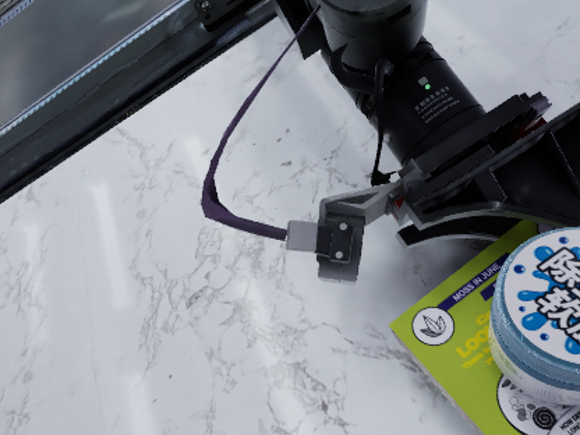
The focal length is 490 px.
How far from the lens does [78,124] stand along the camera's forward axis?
65.1 cm

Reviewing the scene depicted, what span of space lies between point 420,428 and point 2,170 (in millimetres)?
648

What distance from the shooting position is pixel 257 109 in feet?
1.705

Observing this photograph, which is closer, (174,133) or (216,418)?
(216,418)

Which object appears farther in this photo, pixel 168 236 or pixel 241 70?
pixel 241 70

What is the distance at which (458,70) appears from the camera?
0.439m

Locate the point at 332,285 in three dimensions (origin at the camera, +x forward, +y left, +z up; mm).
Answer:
(374, -32, -53)

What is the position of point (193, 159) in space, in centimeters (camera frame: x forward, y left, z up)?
(51.9, 10.5, 6.0)

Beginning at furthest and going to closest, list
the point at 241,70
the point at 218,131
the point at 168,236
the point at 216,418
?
the point at 241,70, the point at 218,131, the point at 168,236, the point at 216,418

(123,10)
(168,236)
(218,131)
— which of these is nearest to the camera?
(168,236)

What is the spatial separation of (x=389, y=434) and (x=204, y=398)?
14.4cm

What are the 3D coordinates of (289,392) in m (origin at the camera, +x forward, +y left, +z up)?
(0.340, 0.001, -0.127)

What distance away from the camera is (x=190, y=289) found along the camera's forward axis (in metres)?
0.427

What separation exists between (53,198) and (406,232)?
0.452 meters

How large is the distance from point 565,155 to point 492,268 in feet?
0.231

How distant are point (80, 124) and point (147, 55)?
5.16 inches

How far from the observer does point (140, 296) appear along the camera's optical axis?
0.446 m

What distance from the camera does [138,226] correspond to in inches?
19.61

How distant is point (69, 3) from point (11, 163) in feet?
1.168

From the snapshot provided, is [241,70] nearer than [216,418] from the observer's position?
No

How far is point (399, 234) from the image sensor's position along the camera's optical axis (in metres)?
0.334

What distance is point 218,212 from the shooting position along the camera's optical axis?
0.284 meters

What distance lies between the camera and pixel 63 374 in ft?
1.418
